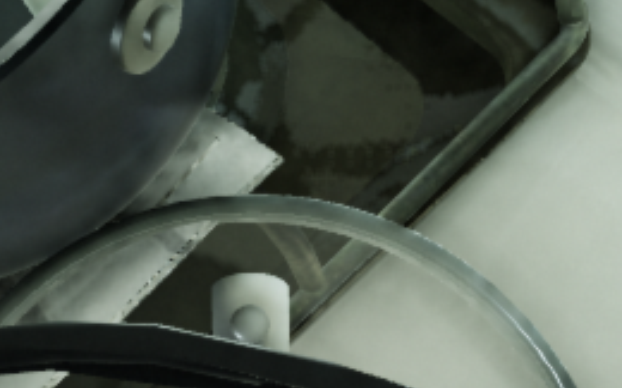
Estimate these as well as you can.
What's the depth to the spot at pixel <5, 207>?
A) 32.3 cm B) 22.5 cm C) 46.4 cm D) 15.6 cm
B) 22.5 cm
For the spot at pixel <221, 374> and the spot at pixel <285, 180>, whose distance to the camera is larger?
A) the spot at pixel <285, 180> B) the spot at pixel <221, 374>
A) the spot at pixel <285, 180>
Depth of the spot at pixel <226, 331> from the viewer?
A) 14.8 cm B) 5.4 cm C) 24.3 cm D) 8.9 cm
C) 24.3 cm
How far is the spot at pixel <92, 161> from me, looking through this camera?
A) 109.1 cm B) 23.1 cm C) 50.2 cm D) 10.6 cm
B) 23.1 cm
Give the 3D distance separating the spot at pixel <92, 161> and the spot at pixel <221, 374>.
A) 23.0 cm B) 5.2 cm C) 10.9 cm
C) 10.9 cm
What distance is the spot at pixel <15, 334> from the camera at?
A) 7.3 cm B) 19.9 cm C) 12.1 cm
C) 12.1 cm
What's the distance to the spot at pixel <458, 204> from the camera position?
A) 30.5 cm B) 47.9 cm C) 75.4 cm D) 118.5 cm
A) 30.5 cm
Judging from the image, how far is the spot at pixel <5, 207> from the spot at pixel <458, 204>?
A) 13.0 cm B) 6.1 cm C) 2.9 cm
A) 13.0 cm
